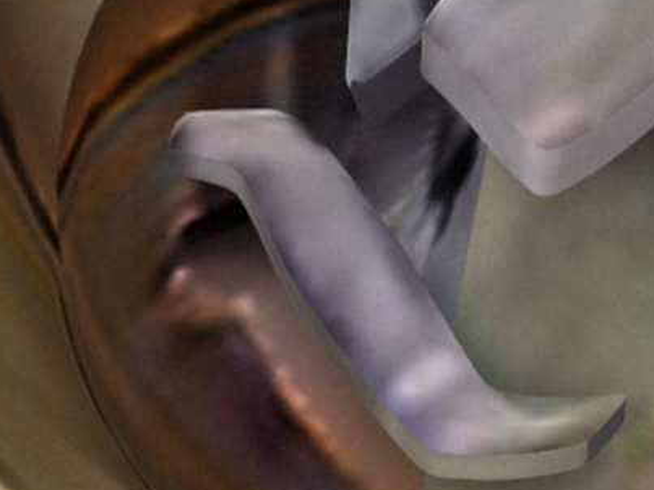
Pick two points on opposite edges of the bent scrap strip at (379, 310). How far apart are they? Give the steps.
True size ≈ 6.2 cm
Edges: (172, 135), (569, 470)
Apparent size = sqrt((569 - 172)^2 + (470 - 135)^2) = 519 px
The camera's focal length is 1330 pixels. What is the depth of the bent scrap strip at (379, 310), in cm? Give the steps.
Distance = focal length * true size / apparent size = 1330 * 6.2 / 519 = 15.9 cm
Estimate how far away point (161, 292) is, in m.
0.182
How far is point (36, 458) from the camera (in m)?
0.141
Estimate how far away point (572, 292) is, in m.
0.167
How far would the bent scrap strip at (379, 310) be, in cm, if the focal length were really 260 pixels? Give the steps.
Distance = focal length * true size / apparent size = 260 * 6.2 / 519 = 3.1 cm
